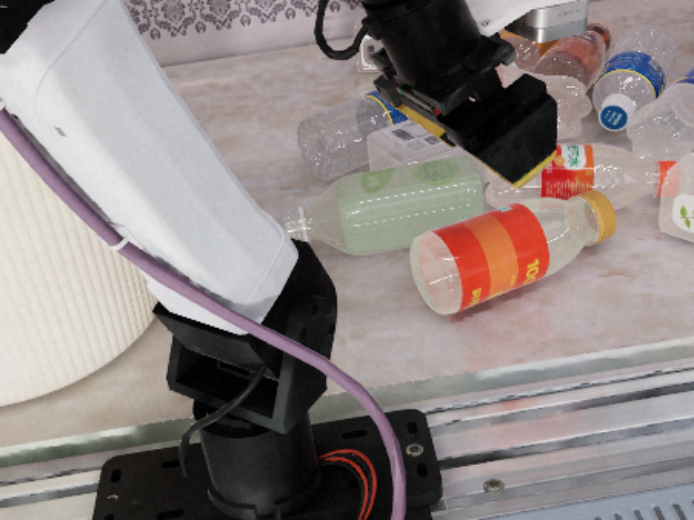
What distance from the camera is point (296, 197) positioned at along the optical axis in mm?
841

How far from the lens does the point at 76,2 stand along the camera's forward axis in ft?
0.99

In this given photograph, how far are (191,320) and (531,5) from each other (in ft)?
0.93

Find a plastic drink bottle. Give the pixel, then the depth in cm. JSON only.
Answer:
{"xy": [645, 65], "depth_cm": 85.1}

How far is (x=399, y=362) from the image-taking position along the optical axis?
62.4 cm

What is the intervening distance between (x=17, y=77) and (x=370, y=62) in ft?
2.61

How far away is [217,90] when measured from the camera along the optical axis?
1.10 meters

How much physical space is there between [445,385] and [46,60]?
0.38 metres

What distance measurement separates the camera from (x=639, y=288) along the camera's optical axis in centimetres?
66.0

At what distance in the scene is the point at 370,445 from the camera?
1.777 feet

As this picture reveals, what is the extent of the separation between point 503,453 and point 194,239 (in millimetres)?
260

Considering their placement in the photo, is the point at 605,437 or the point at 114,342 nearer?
the point at 605,437

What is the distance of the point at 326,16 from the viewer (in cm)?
119.0

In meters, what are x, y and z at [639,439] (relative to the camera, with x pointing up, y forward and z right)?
(-0.107, 0.541, 0.175)

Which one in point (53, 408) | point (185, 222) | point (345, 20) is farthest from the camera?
point (345, 20)

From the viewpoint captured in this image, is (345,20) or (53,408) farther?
(345,20)

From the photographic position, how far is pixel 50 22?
0.30 metres

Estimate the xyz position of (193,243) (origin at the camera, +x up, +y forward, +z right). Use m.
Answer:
(0.007, 0.395, -0.068)
